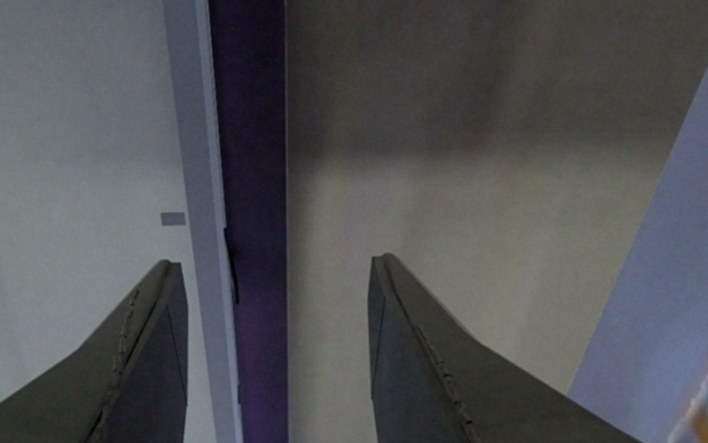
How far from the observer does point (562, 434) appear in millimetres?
88

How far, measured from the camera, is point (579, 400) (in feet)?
1.27

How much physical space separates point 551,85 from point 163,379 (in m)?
0.08

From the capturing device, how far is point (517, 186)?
0.627ft

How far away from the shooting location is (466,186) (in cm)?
19.0

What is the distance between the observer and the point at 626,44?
0.547 feet

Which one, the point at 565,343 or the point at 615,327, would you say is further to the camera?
the point at 615,327

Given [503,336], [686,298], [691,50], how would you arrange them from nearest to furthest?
1. [691,50]
2. [503,336]
3. [686,298]

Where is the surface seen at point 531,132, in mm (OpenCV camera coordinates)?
(27, -14, 181)

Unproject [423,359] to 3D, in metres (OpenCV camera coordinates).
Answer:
(0.006, 0.013, 0.107)

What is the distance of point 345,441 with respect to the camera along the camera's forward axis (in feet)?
0.86

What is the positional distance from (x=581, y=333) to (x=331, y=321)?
0.05 metres

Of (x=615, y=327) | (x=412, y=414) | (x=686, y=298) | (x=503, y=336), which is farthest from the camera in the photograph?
(x=615, y=327)

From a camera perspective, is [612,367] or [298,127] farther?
[612,367]

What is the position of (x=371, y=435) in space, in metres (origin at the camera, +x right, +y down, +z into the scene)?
(0.004, 0.048, 0.262)

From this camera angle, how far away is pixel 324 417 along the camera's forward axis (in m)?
0.25

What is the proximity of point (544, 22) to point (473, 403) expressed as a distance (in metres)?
0.08

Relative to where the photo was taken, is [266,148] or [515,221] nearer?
[266,148]

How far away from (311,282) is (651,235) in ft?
0.37

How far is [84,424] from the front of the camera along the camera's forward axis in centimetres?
9.1

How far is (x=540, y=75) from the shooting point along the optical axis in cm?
17.0

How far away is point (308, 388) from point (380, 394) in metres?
0.11

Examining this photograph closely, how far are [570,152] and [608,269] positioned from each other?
0.04 metres
